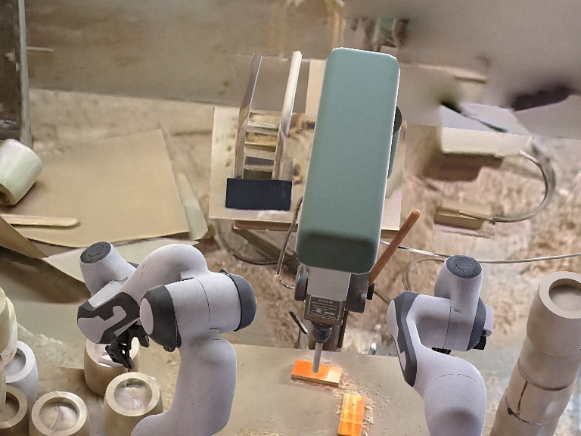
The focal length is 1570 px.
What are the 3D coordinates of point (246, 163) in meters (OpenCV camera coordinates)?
(-0.109, -0.133, 3.877)

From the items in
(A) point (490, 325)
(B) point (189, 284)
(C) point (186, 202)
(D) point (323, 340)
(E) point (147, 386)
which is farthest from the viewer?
(C) point (186, 202)

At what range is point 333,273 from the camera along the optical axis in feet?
10.22

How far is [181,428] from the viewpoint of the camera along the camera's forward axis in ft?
9.58

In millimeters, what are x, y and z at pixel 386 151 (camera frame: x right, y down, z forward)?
(192, -135, 3158)

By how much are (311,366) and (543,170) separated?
1.19 meters

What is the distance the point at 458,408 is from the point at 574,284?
675 millimetres

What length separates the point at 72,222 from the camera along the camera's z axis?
4181 millimetres

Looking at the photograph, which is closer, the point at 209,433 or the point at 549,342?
the point at 209,433

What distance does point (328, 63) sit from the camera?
331.1 centimetres

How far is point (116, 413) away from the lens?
356.4 cm

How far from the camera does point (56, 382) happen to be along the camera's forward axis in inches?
148.21

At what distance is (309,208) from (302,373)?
666 millimetres

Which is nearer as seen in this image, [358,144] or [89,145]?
[358,144]

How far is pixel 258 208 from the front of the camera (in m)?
3.84

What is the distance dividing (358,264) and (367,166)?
8.36 inches

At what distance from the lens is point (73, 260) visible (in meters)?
4.10
